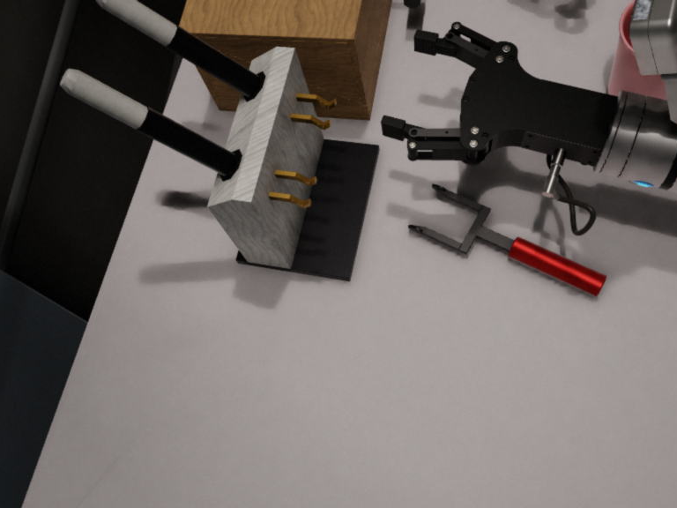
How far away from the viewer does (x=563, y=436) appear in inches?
20.68

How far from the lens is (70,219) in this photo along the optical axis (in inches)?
44.16

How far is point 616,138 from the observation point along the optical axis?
1.561 ft

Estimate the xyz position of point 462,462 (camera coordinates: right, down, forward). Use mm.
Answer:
(91, 153, 528)

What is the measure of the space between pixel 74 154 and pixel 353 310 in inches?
28.32

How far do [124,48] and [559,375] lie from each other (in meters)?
1.024

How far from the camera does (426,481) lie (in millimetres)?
527

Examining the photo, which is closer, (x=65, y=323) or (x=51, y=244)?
(x=65, y=323)

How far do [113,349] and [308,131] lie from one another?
0.248m

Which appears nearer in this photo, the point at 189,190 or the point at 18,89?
the point at 189,190

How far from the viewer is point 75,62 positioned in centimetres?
110.8

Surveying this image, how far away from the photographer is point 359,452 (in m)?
0.541

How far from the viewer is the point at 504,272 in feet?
1.894

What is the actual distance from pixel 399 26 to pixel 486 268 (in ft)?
0.840

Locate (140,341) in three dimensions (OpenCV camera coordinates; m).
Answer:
(-0.169, 0.075, 0.601)

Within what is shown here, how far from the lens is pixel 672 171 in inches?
18.65

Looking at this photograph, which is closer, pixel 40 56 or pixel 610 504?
pixel 610 504
